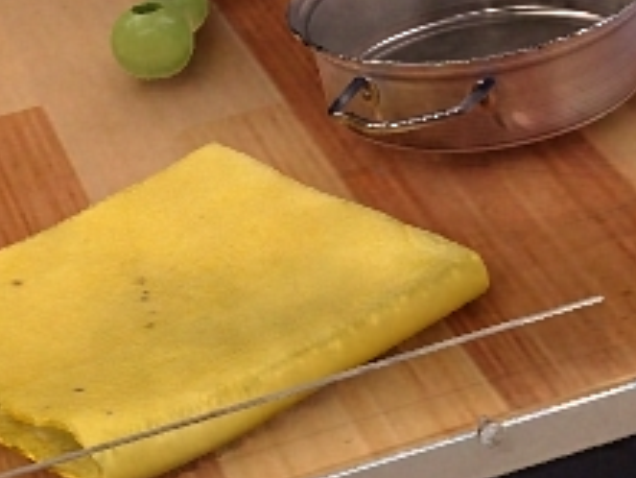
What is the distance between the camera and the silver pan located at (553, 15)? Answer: 713 mm
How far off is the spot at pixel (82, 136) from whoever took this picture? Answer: 700 mm
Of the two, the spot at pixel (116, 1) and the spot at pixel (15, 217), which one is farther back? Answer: the spot at pixel (116, 1)
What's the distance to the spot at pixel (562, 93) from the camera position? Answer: 643 mm
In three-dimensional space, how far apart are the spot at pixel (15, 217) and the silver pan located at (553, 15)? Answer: 157 mm
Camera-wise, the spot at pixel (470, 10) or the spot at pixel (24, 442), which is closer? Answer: the spot at pixel (24, 442)
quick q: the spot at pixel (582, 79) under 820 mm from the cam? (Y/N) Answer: Y
